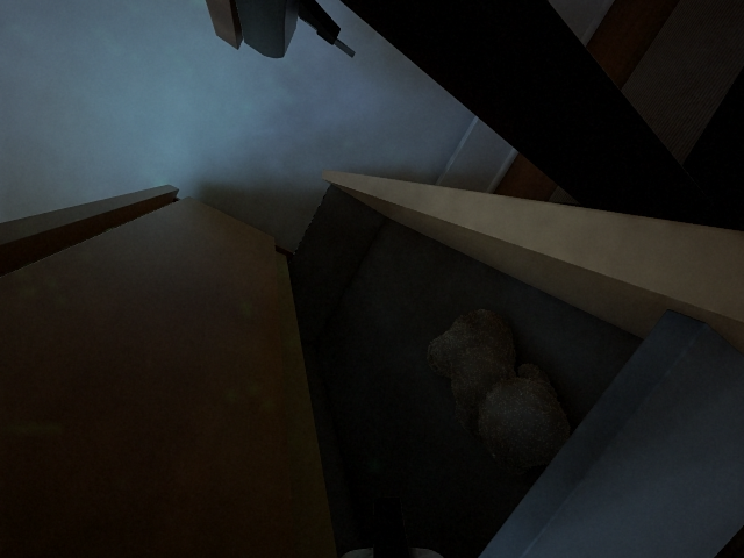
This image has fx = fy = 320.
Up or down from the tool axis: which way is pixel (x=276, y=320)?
up

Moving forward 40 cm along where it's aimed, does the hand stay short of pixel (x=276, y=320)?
no

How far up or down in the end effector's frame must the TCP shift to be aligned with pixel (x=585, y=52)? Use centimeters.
up by 28.4 cm

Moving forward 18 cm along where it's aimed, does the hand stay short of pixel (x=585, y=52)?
no

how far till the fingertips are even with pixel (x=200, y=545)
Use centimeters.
about 0.7 cm

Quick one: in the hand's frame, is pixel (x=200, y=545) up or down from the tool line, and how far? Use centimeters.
down by 1.4 cm

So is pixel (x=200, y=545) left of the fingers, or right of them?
left

